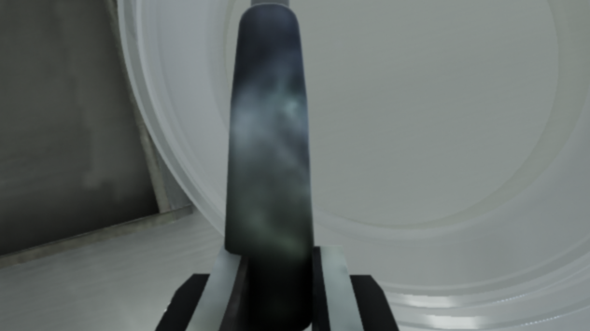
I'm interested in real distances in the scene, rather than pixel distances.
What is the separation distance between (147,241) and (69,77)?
0.107 m

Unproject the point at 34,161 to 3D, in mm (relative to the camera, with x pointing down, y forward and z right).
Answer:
(-2, 202, -152)

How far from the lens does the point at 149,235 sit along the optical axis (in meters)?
0.207

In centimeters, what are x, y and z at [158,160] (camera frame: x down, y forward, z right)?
(-0.2, 17.3, -6.8)

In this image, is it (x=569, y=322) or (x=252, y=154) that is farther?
(x=569, y=322)

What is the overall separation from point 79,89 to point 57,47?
0.092 ft

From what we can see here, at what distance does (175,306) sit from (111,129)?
0.563 feet

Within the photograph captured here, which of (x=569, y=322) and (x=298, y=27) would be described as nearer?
(x=298, y=27)

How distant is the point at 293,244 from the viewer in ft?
0.229

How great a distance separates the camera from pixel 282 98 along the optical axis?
0.249 ft

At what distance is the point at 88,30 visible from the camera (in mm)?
204

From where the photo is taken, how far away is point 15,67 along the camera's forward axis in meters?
0.203

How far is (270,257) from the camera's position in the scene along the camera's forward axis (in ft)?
0.228

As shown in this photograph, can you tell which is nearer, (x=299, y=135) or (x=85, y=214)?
(x=299, y=135)

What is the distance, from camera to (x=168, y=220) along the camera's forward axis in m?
0.172

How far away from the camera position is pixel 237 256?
69mm

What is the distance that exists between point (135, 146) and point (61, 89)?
5.5cm

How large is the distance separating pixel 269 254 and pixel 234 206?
12mm

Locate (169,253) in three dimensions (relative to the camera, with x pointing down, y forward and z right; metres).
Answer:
(0.052, 0.207, -0.075)

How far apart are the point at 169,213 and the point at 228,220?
0.365 ft

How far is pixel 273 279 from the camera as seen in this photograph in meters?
0.069
